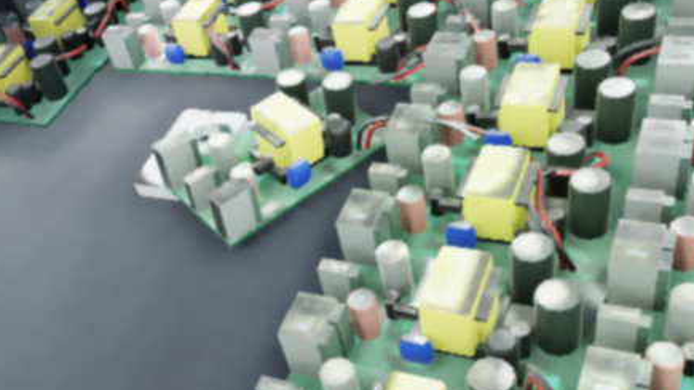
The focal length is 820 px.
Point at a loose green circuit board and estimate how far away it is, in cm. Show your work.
Pixel: (249, 187)
Endpoints: (182, 202), (353, 90)
Size in pixels = √((353 − 182)² + (202 − 90)²) = 204 px
Actual size ≈ 5.4 cm
Distance from the camera = focal length × actual size / size in pixels = 820 × 5.4 / 204 = 21.7 cm
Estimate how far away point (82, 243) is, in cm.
22.5
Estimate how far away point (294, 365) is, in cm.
17.2
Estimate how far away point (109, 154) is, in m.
0.252
